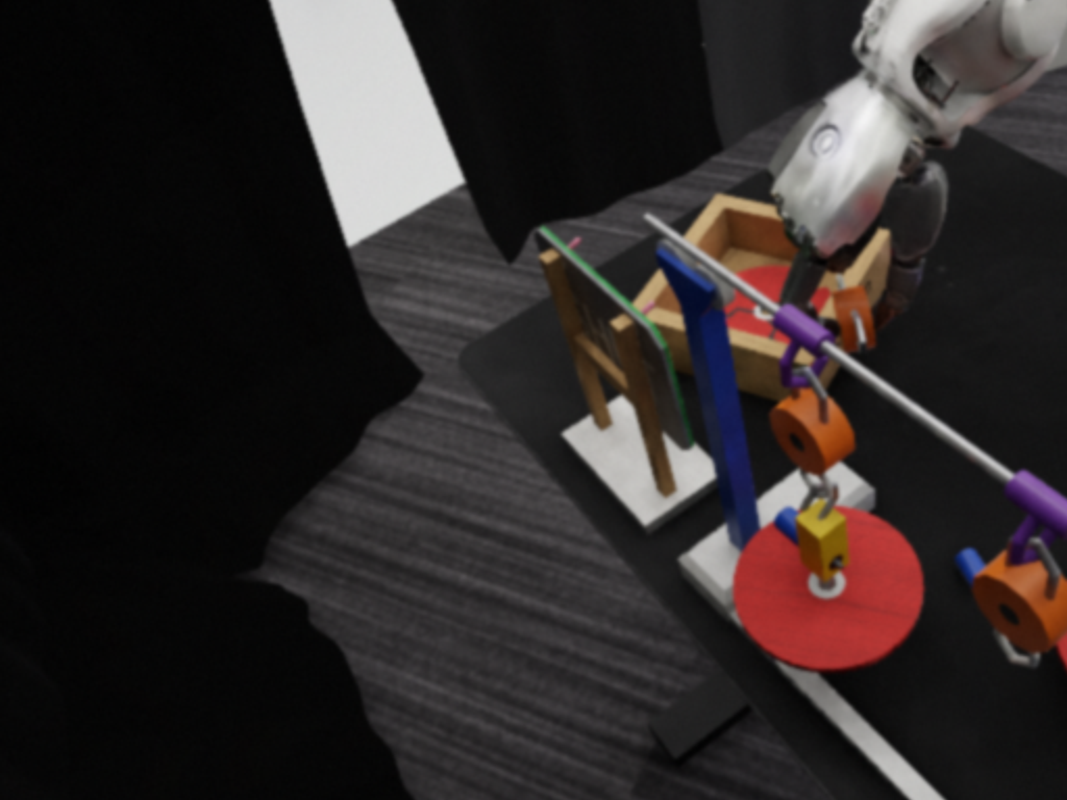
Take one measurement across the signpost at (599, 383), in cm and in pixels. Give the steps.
True span: about 19.1 cm
Endpoints: (554, 305), (675, 514)
Span in the image = sqrt((675 - 554)^2 + (514 - 305)^2) = 241 px
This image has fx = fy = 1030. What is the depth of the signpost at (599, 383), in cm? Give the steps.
Depth = focal length * true span / span in the image = 1030 * 19.1 / 241 = 81.6 cm
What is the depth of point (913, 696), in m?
0.70
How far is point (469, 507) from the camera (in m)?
1.83
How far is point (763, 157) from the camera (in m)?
2.37
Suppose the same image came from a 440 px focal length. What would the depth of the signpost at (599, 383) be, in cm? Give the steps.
Depth = focal length * true span / span in the image = 440 * 19.1 / 241 = 34.9 cm
